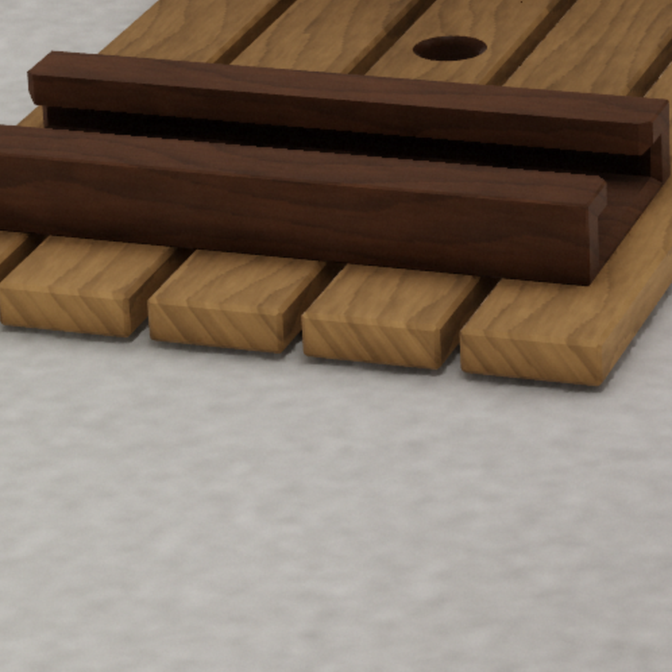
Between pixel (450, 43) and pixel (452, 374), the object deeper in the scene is pixel (450, 43).
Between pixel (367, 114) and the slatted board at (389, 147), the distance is 0.3 in.
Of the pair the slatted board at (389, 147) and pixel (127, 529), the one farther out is the slatted board at (389, 147).
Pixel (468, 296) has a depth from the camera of 20.6 in.
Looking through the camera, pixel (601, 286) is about 20.5 in away.
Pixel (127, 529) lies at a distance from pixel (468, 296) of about 2.5 in.
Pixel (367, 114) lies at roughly 21.8 in from the camera.
